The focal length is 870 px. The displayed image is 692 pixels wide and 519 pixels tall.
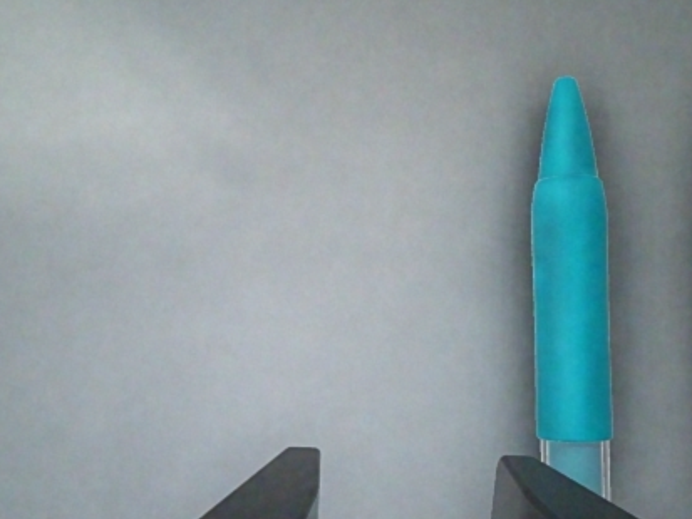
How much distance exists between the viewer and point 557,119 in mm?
140

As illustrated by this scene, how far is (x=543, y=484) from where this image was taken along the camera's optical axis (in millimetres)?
92

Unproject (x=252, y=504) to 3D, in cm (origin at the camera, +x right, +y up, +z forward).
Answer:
(-0.9, -2.4, 8.2)

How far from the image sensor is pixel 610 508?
0.282ft

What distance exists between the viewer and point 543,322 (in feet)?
0.449

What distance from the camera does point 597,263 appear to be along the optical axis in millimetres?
136

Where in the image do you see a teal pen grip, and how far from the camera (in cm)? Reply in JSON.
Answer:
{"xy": [565, 134], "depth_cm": 13.9}

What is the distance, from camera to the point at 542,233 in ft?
0.453

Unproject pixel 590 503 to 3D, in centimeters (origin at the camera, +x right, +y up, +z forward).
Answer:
(2.5, -2.5, 8.7)

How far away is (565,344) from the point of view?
134mm

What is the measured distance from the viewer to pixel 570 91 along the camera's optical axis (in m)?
0.141
